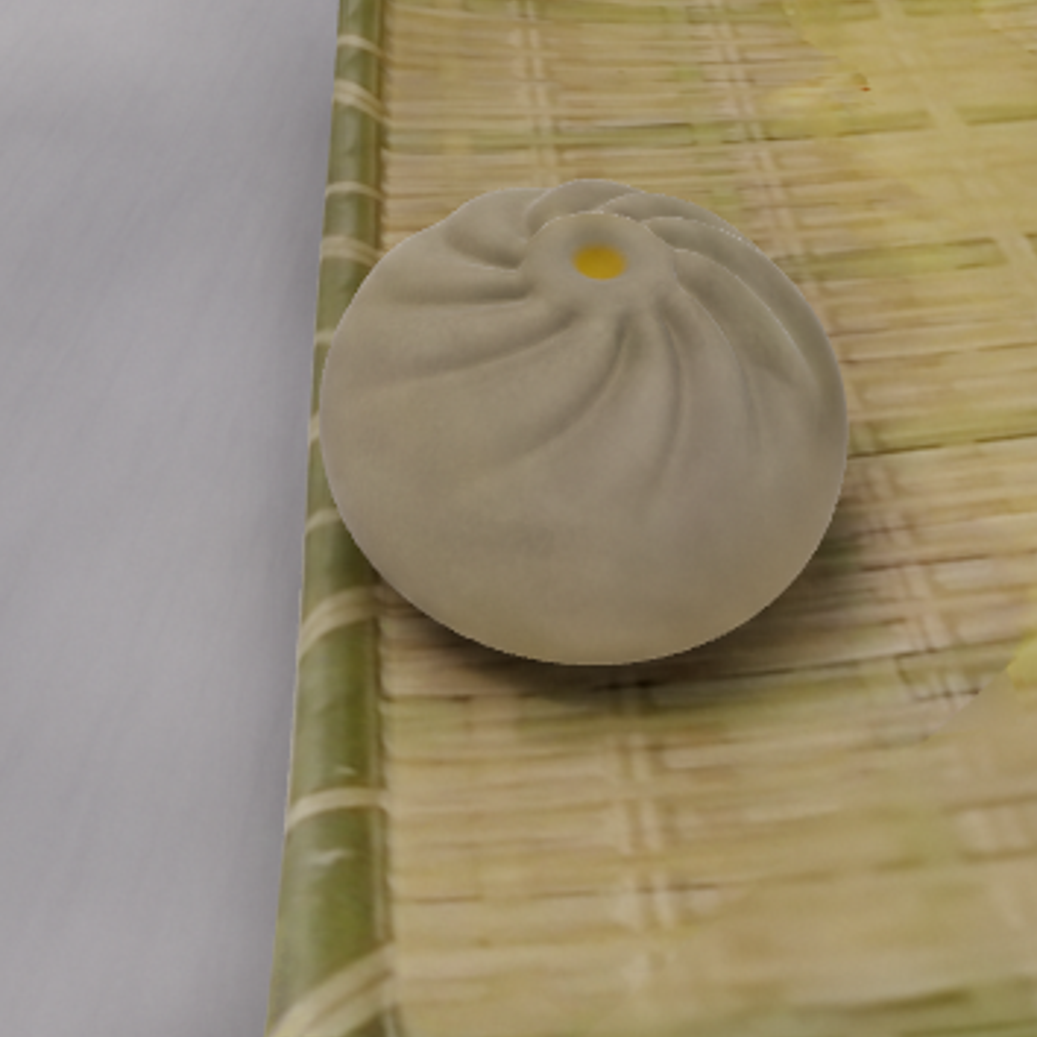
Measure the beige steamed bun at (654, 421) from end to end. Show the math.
Real span ≈ 5.4 cm
Edge pixels: (320, 421), (848, 421)
Apparent span = 848 − 320 = 528 px
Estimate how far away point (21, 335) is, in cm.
16.6
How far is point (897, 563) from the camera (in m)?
0.131
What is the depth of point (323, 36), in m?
0.222
